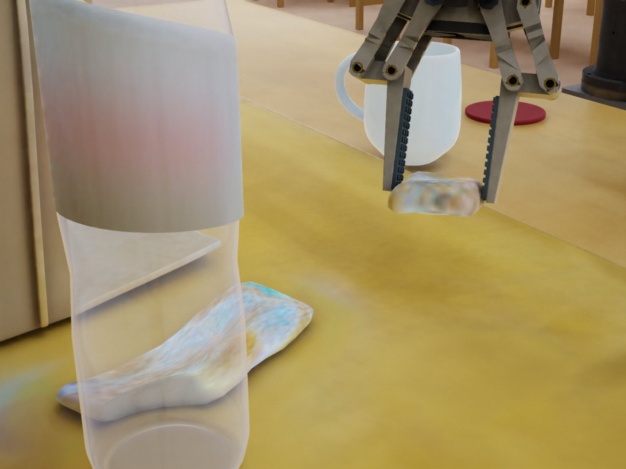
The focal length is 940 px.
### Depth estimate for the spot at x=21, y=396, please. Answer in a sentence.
The spot at x=21, y=396 appears at a camera distance of 16.3 inches.

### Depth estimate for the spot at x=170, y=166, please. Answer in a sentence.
The spot at x=170, y=166 appears at a camera distance of 11.5 inches.

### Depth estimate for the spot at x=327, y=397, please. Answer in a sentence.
The spot at x=327, y=397 appears at a camera distance of 16.2 inches.

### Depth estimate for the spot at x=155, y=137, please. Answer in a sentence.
The spot at x=155, y=137 appears at a camera distance of 11.3 inches.

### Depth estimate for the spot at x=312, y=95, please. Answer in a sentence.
The spot at x=312, y=95 appears at a camera distance of 44.7 inches.

